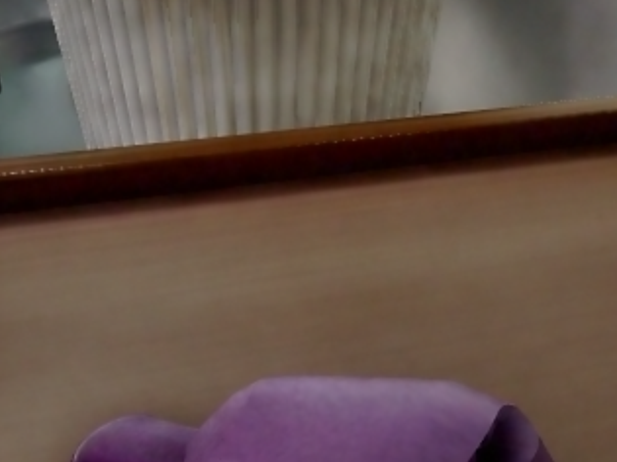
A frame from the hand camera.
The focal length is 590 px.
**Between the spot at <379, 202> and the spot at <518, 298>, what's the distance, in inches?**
2.7 in

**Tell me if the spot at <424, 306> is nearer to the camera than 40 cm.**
yes

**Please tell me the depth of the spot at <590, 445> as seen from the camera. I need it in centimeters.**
16.4 cm

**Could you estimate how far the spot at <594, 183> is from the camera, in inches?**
10.2 in

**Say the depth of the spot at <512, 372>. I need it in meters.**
0.183 m

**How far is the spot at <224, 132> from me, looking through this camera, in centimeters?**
38.7 cm

